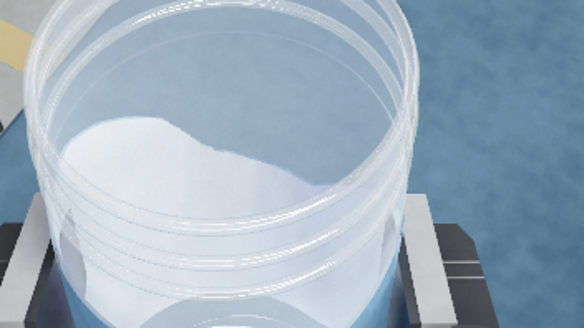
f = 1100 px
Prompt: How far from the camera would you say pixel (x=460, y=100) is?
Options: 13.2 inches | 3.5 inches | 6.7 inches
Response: 13.2 inches

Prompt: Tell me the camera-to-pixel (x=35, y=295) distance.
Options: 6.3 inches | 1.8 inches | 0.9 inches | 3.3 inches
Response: 6.3 inches

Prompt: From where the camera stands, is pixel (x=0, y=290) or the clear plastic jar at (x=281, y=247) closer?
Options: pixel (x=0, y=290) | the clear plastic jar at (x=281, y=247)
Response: the clear plastic jar at (x=281, y=247)

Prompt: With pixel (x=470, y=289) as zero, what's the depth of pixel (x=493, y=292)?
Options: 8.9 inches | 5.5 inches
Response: 5.5 inches

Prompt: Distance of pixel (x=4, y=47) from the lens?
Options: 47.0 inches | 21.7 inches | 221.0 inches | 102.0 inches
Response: 47.0 inches

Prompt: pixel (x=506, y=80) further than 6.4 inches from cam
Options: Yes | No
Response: Yes

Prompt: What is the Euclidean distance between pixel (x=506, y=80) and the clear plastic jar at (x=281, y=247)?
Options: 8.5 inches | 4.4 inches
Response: 8.5 inches

